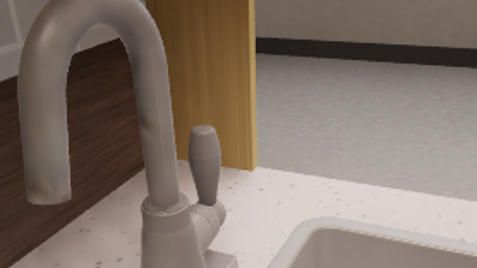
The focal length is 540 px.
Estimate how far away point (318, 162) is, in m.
1.95
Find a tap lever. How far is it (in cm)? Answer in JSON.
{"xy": [201, 152], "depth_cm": 34.2}
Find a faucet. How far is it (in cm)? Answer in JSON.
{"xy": [160, 153], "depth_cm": 29.3}
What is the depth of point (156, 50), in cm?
26.6
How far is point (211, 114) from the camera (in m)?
0.51
